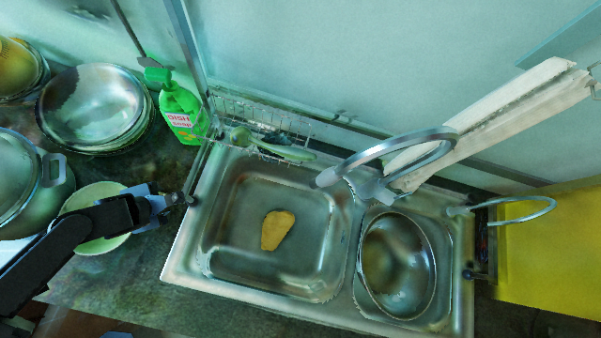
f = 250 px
how far away is the round metal container near (x=90, y=112) from the camera in this shot
1. 66 cm 2. 372 cm 3. 209 cm 4. 118 cm
1
how far away is the steel pot near (x=46, y=188) from the camera in this shot
1. 84 cm 2. 53 cm
2
how far away is the chrome tap near (x=331, y=175) from the camera in this shot
1. 44 cm 2. 76 cm 3. 228 cm 4. 132 cm
1
how far away is pixel (x=177, y=43) from the camera in this shot
1. 54 cm 2. 25 cm 3. 117 cm
1
how far away is the steel basin near (x=399, y=280) from the camera in this shot
1. 159 cm 2. 113 cm 3. 224 cm 4. 81 cm
4
